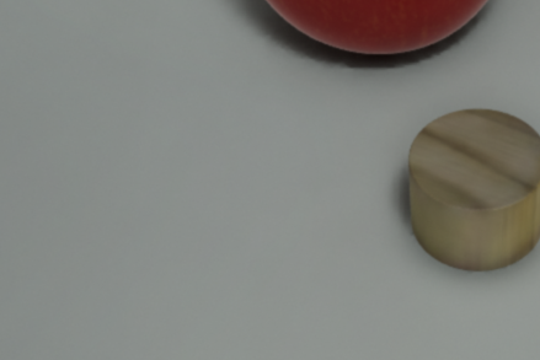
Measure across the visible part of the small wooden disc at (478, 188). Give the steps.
True size ≈ 3.7 cm
Opposite edges: (478, 109), (478, 271)
Size in pixels = 271 - 109 = 162 px
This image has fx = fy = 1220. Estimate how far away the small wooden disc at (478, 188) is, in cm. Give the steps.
Depth = focal length × true size / size in pixels = 1220 × 3.7 / 162 = 27.9 cm
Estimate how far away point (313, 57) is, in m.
0.329
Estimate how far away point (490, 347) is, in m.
0.263
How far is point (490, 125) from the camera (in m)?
0.280
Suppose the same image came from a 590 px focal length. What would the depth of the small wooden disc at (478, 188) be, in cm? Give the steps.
Depth = focal length × true size / size in pixels = 590 × 3.7 / 162 = 13.5 cm
